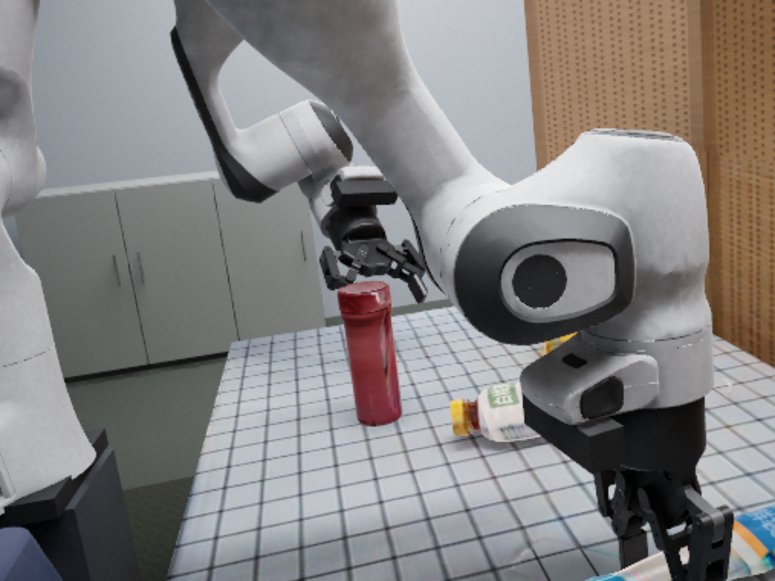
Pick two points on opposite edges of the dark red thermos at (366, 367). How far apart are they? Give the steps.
Physical span ≈ 5.6 cm
Edges: (350, 370), (397, 363)
Span in pixels = √((397 − 350)² + (370 − 363)²) = 48 px
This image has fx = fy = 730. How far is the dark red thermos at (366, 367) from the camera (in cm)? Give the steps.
Depth = focal length × physical span / span in pixels = 730 × 5.6 / 48 = 85.2 cm
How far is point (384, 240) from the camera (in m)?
1.051
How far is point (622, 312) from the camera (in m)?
0.459
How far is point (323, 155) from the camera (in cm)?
101.9
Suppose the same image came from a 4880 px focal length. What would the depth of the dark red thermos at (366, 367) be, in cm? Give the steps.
Depth = focal length × physical span / span in pixels = 4880 × 5.6 / 48 = 569.3 cm
